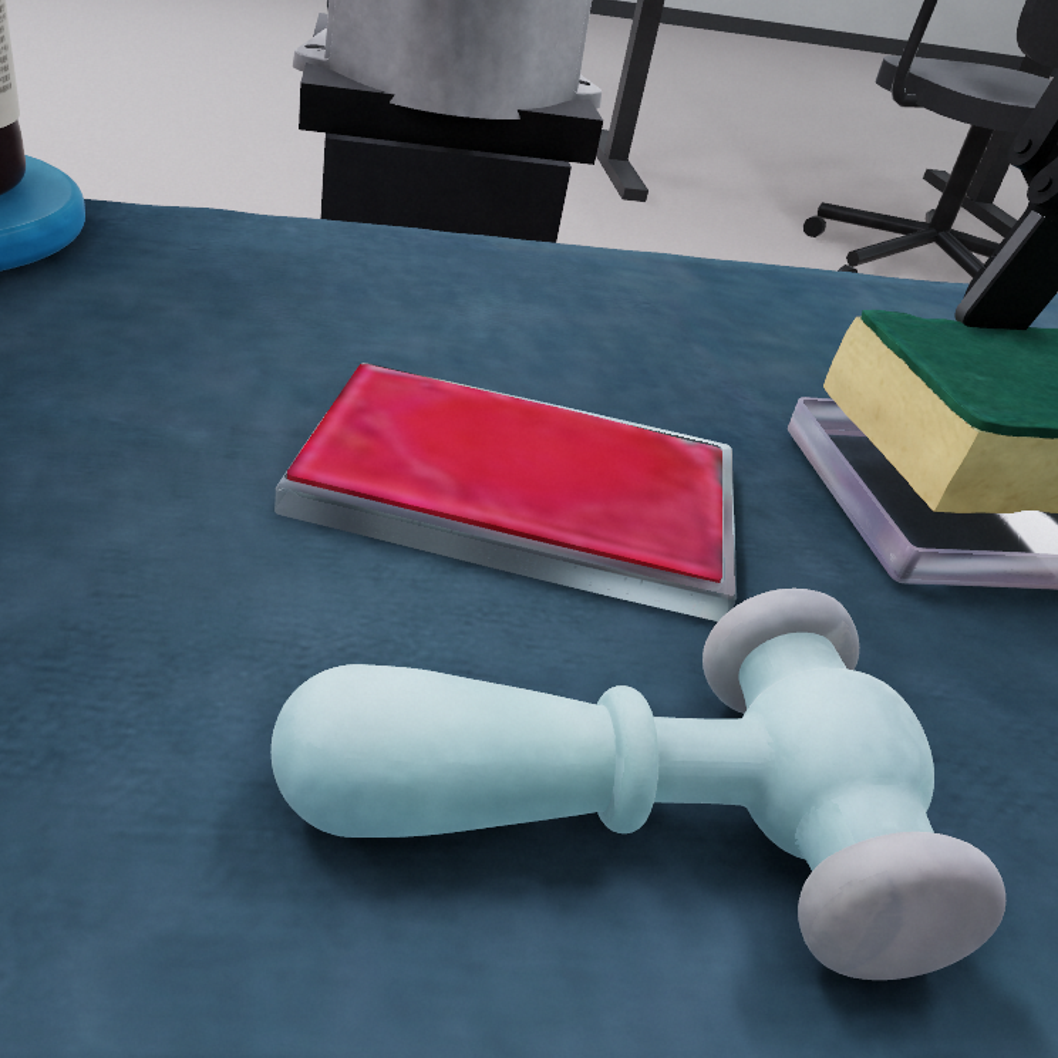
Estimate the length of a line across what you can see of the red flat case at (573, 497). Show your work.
Real size ≈ 12.0 cm
Edges: (310, 436), (735, 535)
Size in the image = sqrt((735 - 310)^2 + (535 - 436)^2) = 436 px
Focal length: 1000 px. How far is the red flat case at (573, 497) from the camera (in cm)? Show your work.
Depth = focal length * real size / size in the image = 1000 * 12.0 / 436 = 27.5 cm
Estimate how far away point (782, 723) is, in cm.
18.5
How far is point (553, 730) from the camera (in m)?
0.179
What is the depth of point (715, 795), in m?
0.186
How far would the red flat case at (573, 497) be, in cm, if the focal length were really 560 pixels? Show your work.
Depth = focal length * real size / size in the image = 560 * 12.0 / 436 = 15.4 cm
